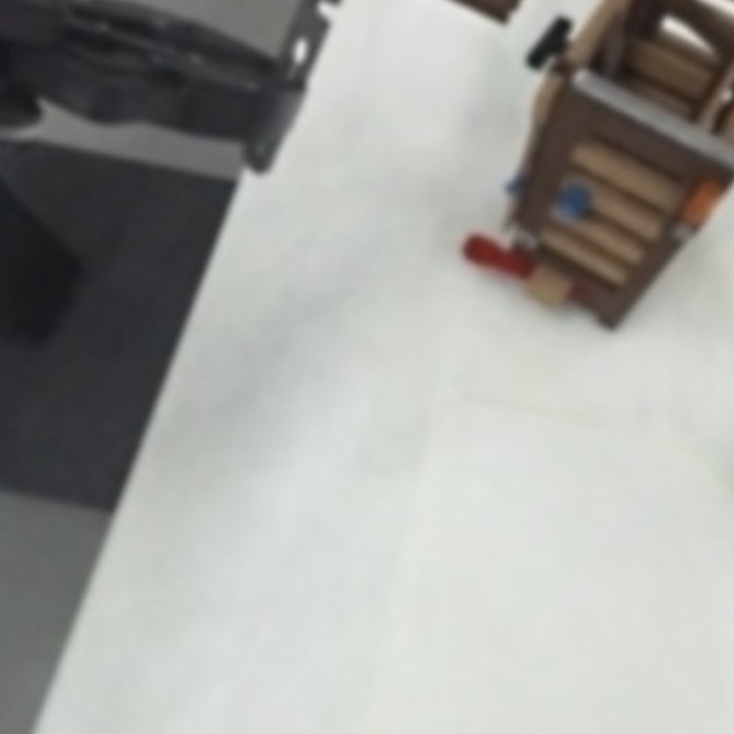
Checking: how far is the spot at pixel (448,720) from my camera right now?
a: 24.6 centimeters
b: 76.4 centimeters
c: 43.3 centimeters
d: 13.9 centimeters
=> c: 43.3 centimeters
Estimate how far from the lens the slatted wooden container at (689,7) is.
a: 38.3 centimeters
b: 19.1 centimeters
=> a: 38.3 centimeters
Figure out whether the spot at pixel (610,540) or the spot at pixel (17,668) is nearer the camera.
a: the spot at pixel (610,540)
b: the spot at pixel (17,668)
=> a: the spot at pixel (610,540)
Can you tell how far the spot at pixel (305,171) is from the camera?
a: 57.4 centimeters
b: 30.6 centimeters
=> a: 57.4 centimeters
